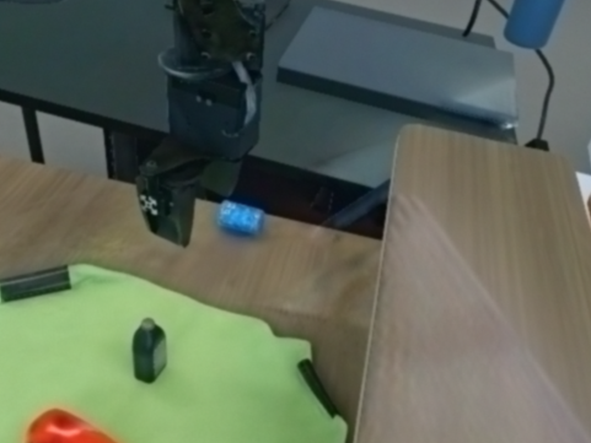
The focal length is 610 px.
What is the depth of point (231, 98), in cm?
31.5
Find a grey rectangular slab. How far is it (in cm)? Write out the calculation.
Pixel: (390, 79)
Endpoints: (291, 42), (517, 98)
Apparent size = √((517 - 291)² + (98 - 42)²) = 233 px
Actual size ≈ 36.0 cm
Depth = focal length × actual size / apparent size = 610 × 36.0 / 233 = 94.2 cm
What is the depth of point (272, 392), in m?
0.41
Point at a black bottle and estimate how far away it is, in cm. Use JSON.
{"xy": [148, 362], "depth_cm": 38.4}
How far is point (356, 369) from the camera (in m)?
0.43
